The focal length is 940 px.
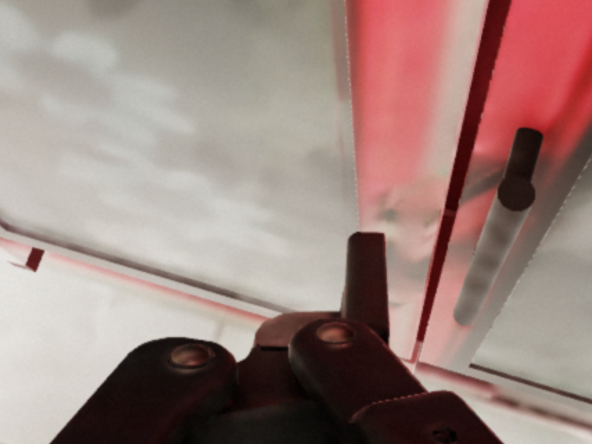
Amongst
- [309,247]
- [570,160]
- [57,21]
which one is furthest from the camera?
[309,247]

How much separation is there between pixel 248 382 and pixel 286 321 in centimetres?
1.8

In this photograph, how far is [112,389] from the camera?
0.110 meters

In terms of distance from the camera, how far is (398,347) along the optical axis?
64.4 centimetres

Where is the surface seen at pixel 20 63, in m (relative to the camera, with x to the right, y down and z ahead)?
(-0.104, -0.060, 0.362)

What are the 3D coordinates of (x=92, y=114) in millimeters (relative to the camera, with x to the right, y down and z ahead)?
(-83, -44, 392)

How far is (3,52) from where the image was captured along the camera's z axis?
356 millimetres

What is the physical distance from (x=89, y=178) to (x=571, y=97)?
0.311 m

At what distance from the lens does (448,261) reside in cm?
41.3

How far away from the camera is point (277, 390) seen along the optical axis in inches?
4.72

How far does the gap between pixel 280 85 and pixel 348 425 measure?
21.0 cm

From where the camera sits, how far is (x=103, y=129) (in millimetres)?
407

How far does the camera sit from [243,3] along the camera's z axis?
25.8cm

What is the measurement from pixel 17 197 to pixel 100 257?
3.97 inches

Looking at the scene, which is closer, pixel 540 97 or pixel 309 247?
pixel 540 97

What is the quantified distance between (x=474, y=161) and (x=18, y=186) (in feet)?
1.141

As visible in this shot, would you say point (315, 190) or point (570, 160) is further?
point (315, 190)

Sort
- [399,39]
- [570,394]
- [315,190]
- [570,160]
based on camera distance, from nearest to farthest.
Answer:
[399,39], [570,160], [315,190], [570,394]

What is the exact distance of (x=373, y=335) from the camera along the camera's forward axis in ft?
0.397

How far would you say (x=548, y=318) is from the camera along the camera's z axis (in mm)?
464

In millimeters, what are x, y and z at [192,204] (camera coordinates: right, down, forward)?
(-52, -9, 478)

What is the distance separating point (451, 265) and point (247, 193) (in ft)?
0.319

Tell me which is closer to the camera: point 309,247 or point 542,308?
point 542,308
